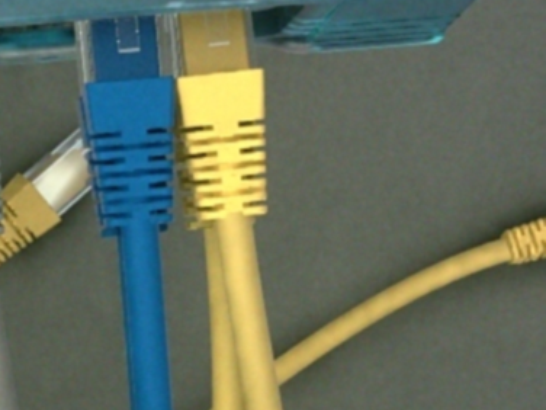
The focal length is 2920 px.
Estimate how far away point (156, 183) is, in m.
0.453
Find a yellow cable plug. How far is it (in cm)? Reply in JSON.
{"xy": [209, 101], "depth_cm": 44.1}
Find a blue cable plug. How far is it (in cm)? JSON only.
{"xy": [131, 103], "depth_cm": 43.9}
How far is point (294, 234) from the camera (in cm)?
72.8
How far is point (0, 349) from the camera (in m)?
0.442
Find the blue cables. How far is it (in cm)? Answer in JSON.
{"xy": [143, 314], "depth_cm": 44.1}
